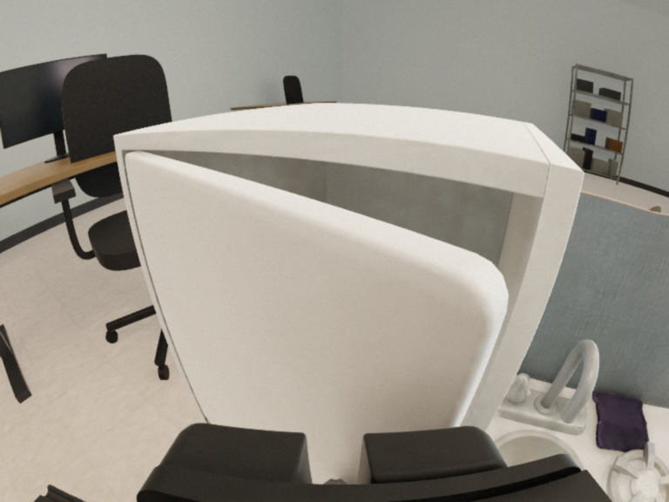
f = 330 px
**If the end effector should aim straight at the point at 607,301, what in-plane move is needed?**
372mm right; 3mm up

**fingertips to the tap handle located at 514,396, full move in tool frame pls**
248mm right; 137mm down; 244mm forward

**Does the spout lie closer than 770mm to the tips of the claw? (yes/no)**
yes

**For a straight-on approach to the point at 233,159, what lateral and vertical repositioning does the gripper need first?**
106mm left; 167mm up

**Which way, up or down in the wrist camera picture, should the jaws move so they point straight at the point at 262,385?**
up

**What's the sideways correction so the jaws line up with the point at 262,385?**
35mm left

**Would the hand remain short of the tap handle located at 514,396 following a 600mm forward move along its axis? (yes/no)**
no

